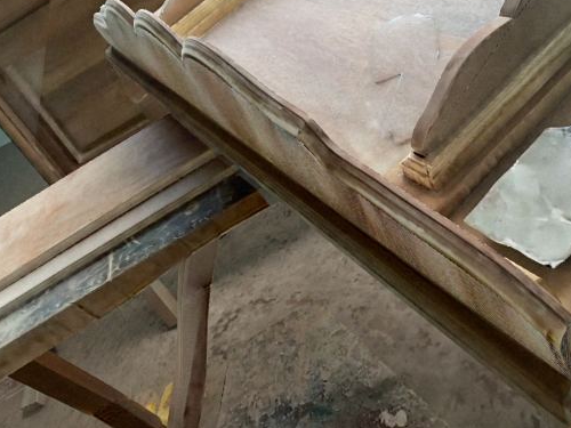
Of the spot at pixel [539, 5] and the spot at pixel [477, 244], which is a longer way from the camera? Reply in plain English.
In terms of distance to the camera, between the spot at pixel [539, 5] and the spot at pixel [477, 244] the larger belongs to the spot at pixel [539, 5].

How far is the spot at pixel [477, 244] to the spot at pixel [358, 50]? Reply in plain English.
A string stretched from the spot at pixel [477, 244] to the spot at pixel [358, 50] would measure 16.8 in.

How far would I have to move to get from the spot at pixel [53, 38] to the spot at pixel [159, 216] in a straight line? Reply in plain English.
The 3D distance between the spot at pixel [53, 38] and the spot at pixel [159, 216] comes to 37.7 in.

Out of the spot at pixel [488, 259] and the spot at pixel [159, 216], which is closer in? Reply in plain English.
Depth-wise, of the spot at pixel [488, 259] and the spot at pixel [159, 216], the nearer is the spot at pixel [488, 259].

distance camera the spot at pixel [358, 50]
Reply in plain English.
The z-distance from the camera to the spot at pixel [358, 50] is 25.2 in.

What distance is the spot at pixel [53, 38] from the camera at? Reply in plain English.
The camera depth at the spot at pixel [53, 38] is 55.4 in.

